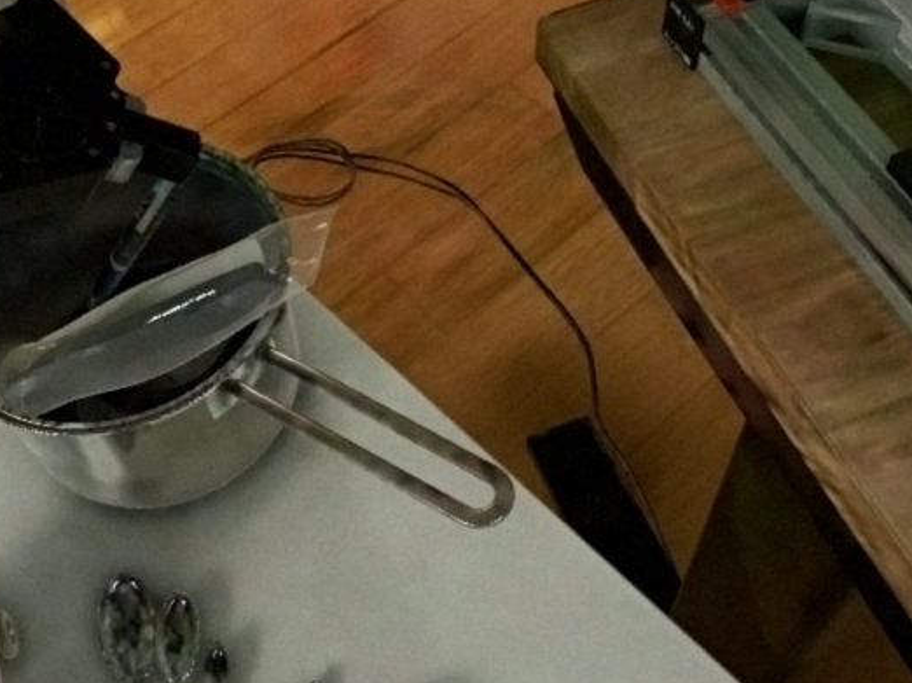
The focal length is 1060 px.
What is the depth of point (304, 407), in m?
0.558
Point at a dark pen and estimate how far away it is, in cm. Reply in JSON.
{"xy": [156, 208], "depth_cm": 51.1}
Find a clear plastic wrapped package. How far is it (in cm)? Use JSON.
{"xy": [119, 348], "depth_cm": 49.8}
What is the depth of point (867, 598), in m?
0.522
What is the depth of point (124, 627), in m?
0.494
